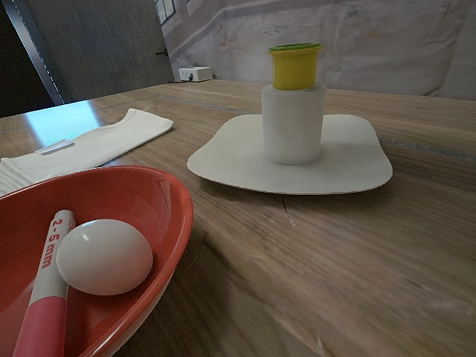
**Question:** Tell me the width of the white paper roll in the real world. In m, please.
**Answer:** 0.066

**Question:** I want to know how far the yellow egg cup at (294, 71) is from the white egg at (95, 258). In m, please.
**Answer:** 0.220

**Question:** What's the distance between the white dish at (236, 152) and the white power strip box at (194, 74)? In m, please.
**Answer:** 0.707

